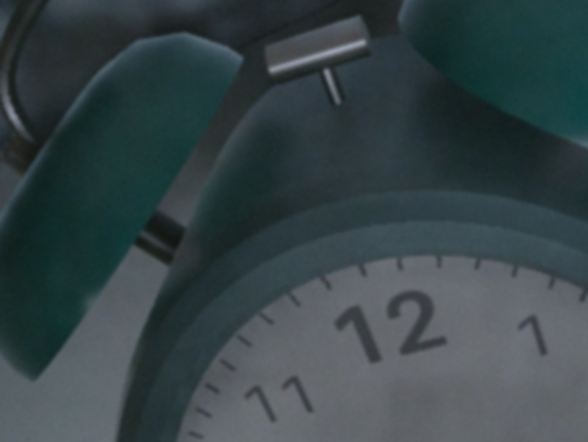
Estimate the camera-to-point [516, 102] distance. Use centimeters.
about 7.5 cm
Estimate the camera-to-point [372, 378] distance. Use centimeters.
about 9.0 cm
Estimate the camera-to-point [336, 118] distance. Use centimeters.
about 9.2 cm
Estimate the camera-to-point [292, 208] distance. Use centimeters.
about 7.9 cm
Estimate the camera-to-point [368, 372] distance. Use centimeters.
about 9.0 cm
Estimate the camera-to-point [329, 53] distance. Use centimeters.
about 9.1 cm
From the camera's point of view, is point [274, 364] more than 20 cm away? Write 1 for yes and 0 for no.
0
